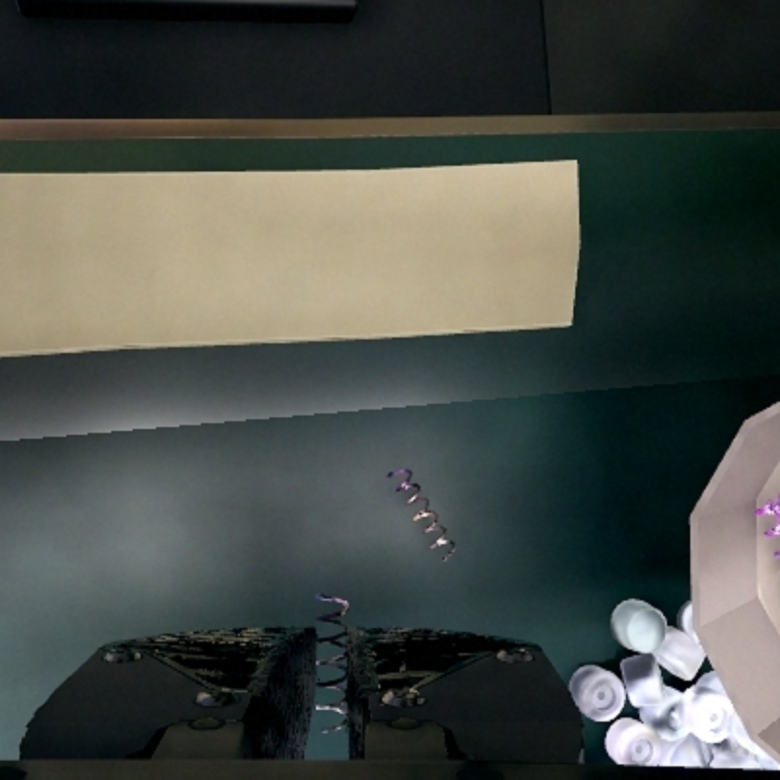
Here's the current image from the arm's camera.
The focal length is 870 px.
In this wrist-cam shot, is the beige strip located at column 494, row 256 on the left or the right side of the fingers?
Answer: right
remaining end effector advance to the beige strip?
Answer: roughly 1.7 inches
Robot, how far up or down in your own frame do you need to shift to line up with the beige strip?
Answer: 3.4 inches up
